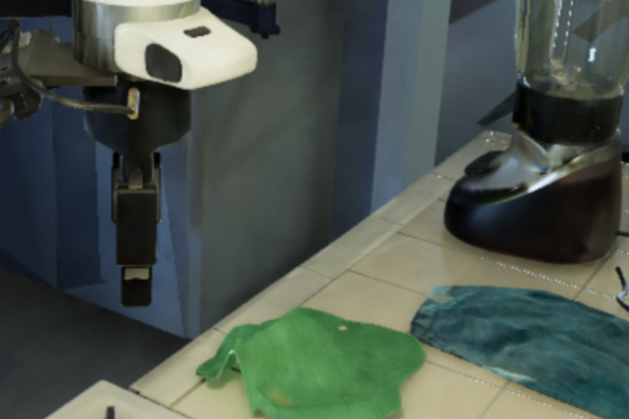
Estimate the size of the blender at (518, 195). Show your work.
Real size ≈ 18.8 cm
Endpoints: (448, 194), (622, 197)
Size in pixels = sqrt((622 - 448)^2 + (197 - 194)^2) = 174 px
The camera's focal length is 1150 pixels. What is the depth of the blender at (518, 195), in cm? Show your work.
Distance = focal length * real size / size in pixels = 1150 * 18.8 / 174 = 124.3 cm
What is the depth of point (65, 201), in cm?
263.9
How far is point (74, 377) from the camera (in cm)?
259.0
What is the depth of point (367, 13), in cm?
278.1
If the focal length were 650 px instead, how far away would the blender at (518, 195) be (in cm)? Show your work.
Distance = focal length * real size / size in pixels = 650 * 18.8 / 174 = 70.2 cm
